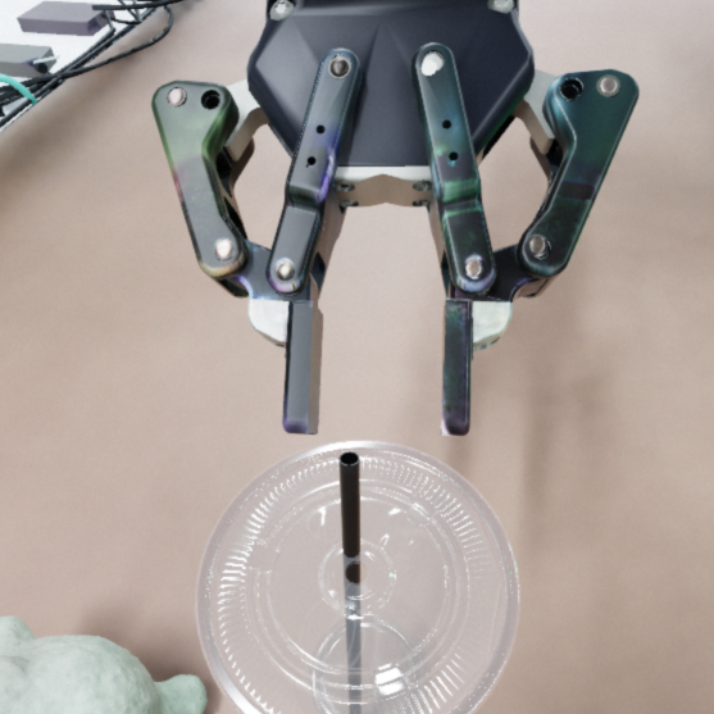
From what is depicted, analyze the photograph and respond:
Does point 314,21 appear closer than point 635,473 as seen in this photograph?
Yes

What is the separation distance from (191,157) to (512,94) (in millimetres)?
92

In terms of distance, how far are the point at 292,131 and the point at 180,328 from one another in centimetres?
31.6

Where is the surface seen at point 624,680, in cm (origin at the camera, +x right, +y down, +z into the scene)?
(13.7, 16.5, 26.9)

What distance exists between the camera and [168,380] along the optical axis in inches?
16.46

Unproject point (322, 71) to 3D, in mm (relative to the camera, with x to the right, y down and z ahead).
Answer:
(-9, -77, 160)

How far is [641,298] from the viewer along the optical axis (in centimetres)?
45.9

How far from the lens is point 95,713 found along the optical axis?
20.6 centimetres

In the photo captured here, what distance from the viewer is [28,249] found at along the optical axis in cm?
53.3

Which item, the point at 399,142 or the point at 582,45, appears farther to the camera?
the point at 582,45

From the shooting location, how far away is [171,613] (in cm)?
30.0

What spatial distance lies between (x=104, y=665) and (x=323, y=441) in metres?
0.189

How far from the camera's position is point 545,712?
0.260 metres

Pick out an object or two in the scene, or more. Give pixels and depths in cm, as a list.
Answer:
- black straw (351,536): 16.6 cm
- green plush toy (33,699): 20.1 cm
- clear lid (349,640): 15.4 cm

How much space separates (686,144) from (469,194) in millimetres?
593

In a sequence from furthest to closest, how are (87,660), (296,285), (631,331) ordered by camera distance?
(631,331) → (87,660) → (296,285)

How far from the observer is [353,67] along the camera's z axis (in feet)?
0.524

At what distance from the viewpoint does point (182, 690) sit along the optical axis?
25.3cm
